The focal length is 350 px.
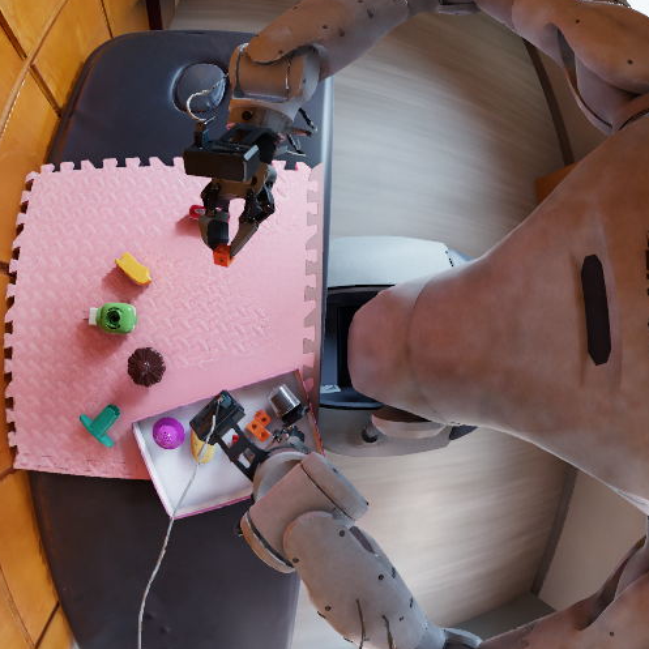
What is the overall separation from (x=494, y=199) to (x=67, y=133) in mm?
1669

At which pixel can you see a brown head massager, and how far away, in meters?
(152,370), 0.503 meters

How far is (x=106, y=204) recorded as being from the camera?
520 millimetres

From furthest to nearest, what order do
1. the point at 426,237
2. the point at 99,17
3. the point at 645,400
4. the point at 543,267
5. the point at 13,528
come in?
the point at 426,237 → the point at 99,17 → the point at 13,528 → the point at 543,267 → the point at 645,400

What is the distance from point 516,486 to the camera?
148.2 centimetres

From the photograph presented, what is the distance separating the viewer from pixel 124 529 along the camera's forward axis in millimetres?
507

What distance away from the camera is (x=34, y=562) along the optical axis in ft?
1.39

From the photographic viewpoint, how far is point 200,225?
383 millimetres

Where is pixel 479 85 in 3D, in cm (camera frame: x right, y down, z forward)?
(90.8, -136.3, 153.8)

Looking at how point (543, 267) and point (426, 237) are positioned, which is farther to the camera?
point (426, 237)

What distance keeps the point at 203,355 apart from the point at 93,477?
0.32m

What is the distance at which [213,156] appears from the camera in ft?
0.91

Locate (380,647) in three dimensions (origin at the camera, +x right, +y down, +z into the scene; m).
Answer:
(0.064, 0.306, 0.230)

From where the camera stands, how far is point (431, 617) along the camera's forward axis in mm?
1332

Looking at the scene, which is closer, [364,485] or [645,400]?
[645,400]

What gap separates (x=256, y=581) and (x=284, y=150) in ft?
2.57

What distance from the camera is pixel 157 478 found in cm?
51.0

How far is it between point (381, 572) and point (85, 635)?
2.781ft
